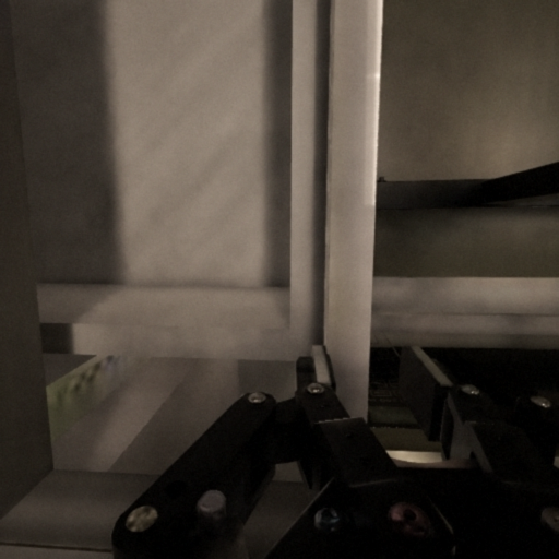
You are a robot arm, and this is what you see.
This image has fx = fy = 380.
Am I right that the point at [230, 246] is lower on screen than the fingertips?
No
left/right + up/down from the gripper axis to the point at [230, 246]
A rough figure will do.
8 centimetres to the left, 3 centimetres up
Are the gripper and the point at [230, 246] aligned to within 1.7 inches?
No
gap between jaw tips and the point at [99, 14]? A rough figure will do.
31 centimetres
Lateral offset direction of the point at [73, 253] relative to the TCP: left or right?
Left
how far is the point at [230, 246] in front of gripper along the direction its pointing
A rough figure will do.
14 centimetres
